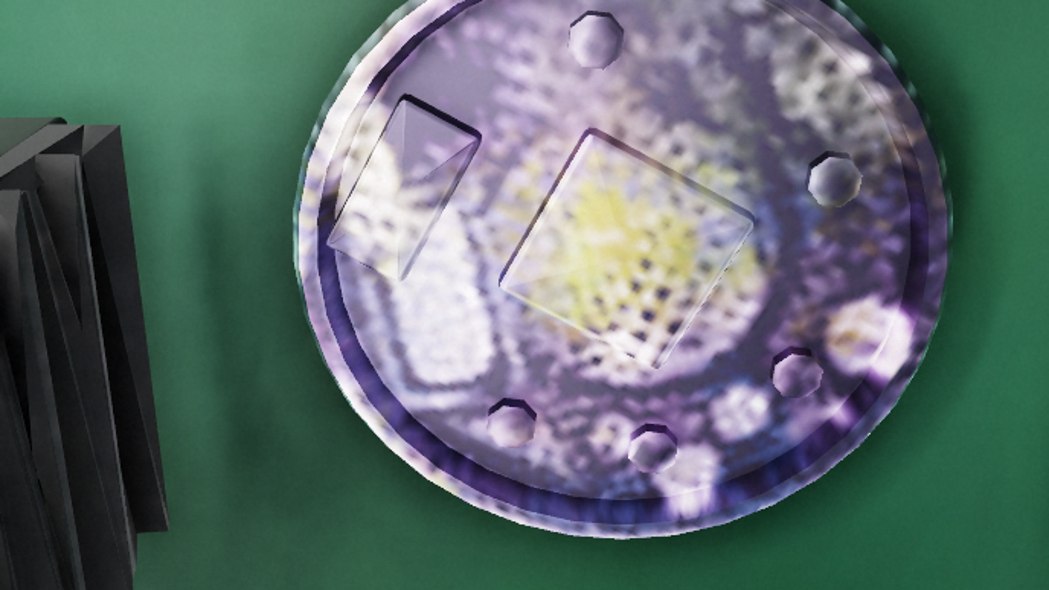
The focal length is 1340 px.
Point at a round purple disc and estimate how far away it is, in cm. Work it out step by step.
Pixel: (753, 249)
Edge pixels: (294, 231), (952, 231)
Apparent size = 952 - 294 = 658 px
Real size ~ 4.3 cm
Distance from the camera = focal length * real size / apparent size = 1340 * 4.3 / 658 = 8.8 cm
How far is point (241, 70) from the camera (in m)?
0.092
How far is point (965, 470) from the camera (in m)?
0.104
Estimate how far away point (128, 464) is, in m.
0.085
